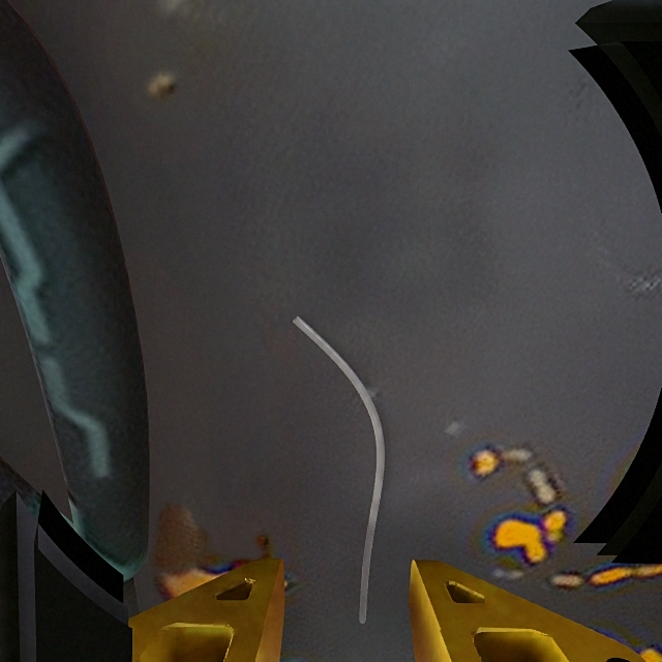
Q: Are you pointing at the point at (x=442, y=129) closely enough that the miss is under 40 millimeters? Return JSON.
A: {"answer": false}
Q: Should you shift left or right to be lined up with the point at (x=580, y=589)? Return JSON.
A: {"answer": "right"}
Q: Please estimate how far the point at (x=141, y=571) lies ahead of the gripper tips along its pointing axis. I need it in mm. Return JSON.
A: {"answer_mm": 21}
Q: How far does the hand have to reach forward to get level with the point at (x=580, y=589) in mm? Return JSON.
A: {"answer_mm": 19}
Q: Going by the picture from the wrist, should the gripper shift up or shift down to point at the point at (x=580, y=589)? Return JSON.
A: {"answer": "down"}
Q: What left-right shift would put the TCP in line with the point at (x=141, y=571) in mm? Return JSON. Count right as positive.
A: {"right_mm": -48}
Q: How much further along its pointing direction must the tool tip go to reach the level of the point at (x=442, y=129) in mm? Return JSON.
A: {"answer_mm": 26}
